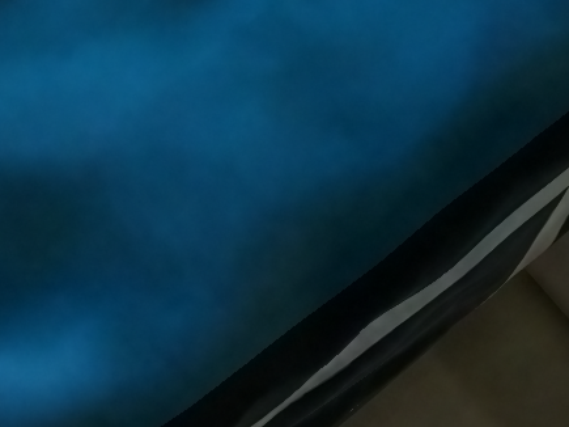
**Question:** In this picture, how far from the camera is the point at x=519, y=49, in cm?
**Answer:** About 9.0 centimeters

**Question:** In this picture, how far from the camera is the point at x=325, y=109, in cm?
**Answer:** About 8.8 centimeters

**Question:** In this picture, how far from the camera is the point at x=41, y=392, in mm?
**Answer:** About 80 millimeters

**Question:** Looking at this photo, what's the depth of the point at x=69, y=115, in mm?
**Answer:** About 86 millimeters

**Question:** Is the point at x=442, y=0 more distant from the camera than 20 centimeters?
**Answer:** No

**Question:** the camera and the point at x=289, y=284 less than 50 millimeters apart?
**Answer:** No

